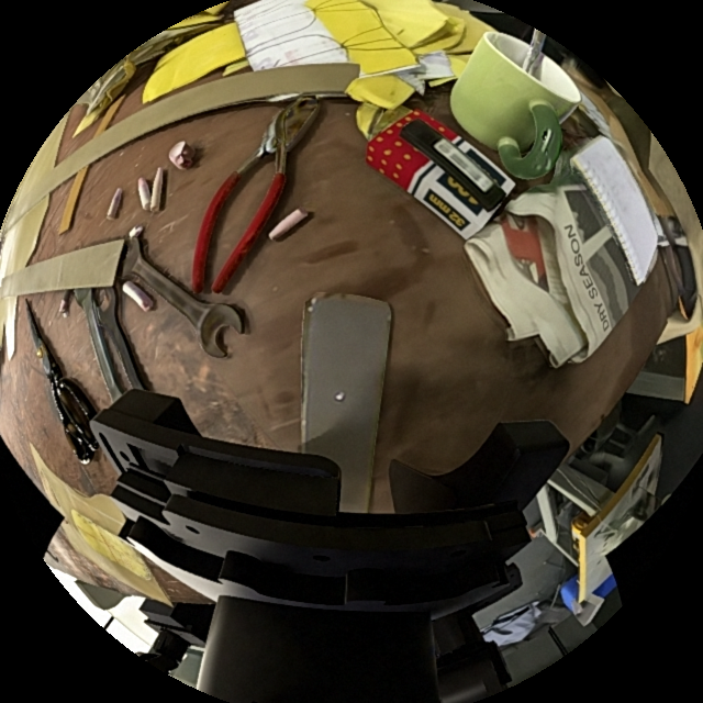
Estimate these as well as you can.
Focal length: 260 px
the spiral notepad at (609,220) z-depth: 0.13 metres
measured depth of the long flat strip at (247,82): 0.12 metres
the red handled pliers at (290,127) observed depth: 0.13 metres
